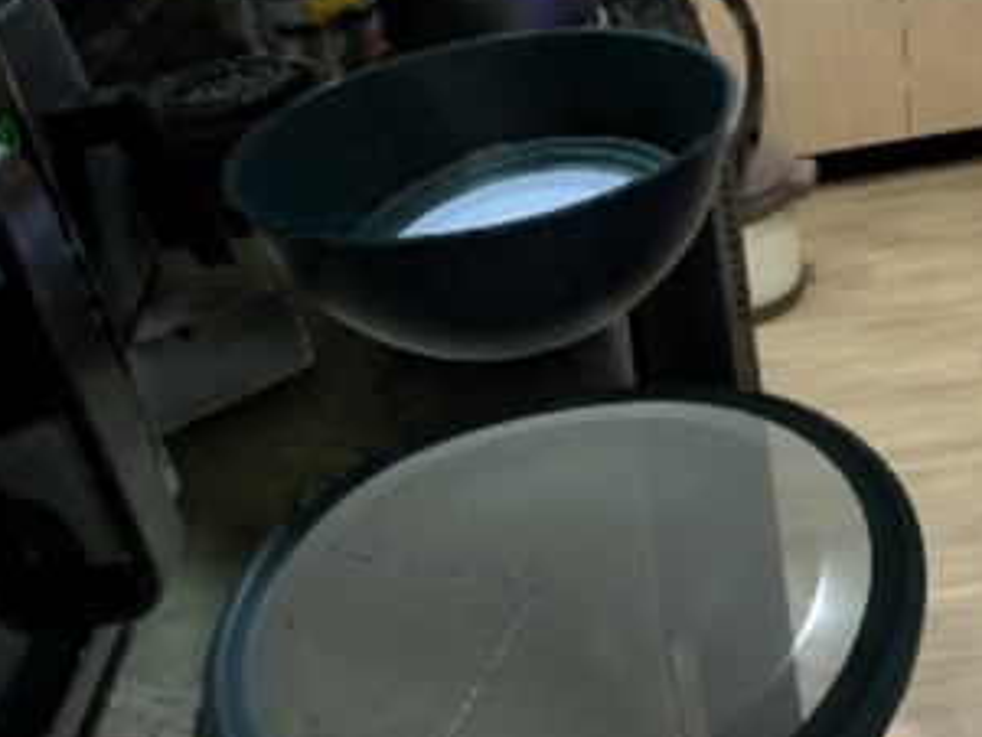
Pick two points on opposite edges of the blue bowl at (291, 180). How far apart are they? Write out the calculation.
Physical span ≈ 24.5 cm
Edges: (258, 237), (723, 159)
Span in pixels = √((723 − 258)² + (237 − 159)²) = 471 px
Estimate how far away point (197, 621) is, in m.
0.576
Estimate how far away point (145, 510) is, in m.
0.483
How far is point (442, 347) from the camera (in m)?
0.674
